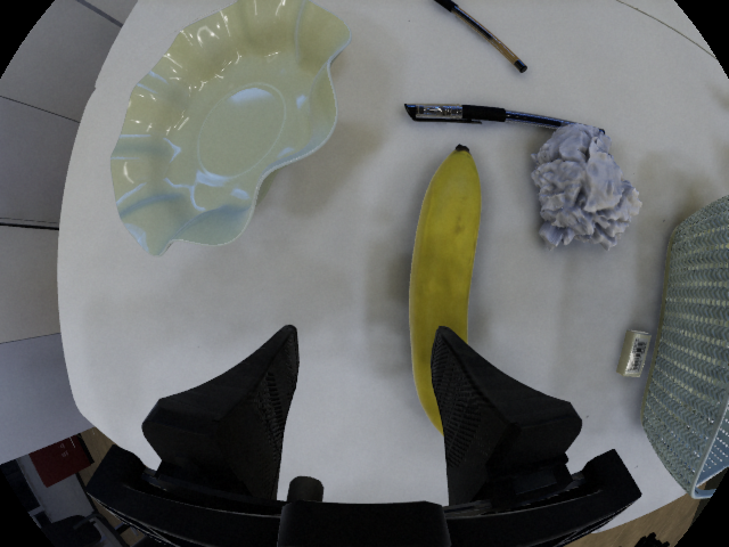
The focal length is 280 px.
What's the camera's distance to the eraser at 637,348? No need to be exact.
13 centimetres
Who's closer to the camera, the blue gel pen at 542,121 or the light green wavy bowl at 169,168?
the blue gel pen
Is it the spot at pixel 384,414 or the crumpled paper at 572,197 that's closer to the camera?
the crumpled paper at 572,197
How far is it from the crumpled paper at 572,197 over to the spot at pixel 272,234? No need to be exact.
19 centimetres
